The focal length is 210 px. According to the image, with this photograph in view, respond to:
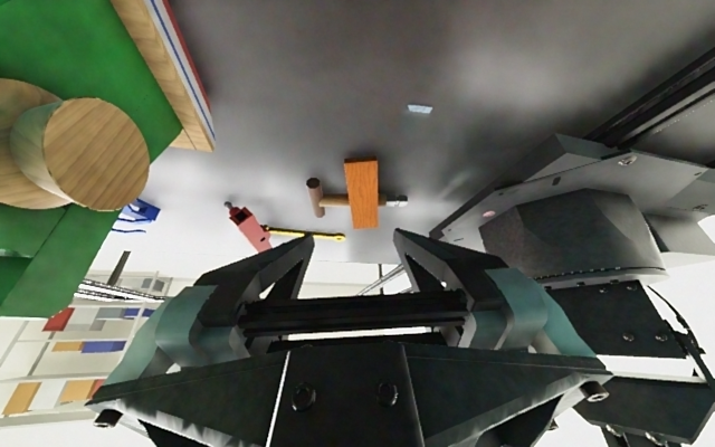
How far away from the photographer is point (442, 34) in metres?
0.12

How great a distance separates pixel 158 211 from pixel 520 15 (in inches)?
15.45

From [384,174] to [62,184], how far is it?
0.672 feet

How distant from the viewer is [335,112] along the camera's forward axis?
0.16 m

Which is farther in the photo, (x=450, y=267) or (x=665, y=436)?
(x=665, y=436)

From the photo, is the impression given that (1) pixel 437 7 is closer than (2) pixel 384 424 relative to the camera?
No

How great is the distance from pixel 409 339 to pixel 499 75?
17.0 cm

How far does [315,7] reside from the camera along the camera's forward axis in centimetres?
10.8

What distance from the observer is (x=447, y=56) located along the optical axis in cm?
12.8

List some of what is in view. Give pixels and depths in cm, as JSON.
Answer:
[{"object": "rod", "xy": [295, 232], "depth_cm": 33.8}, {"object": "red bar", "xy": [258, 232], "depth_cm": 28.5}, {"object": "toy ship windlass", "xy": [39, 138], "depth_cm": 4.8}, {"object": "toy handle", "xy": [335, 199], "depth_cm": 24.5}, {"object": "blue bracket", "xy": [149, 208], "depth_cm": 26.6}, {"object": "orange block", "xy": [364, 203], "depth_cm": 22.7}]

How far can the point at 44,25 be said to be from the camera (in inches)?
2.37

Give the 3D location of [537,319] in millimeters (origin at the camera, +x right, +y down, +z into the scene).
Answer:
(59, 31, 69)

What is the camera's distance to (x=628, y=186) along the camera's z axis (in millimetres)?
186

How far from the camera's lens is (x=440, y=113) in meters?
0.16

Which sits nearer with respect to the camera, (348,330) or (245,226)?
(348,330)

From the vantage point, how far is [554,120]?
169 mm

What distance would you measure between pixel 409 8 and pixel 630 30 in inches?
4.96

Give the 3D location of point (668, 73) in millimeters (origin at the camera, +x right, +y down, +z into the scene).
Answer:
(203, -98, 138)
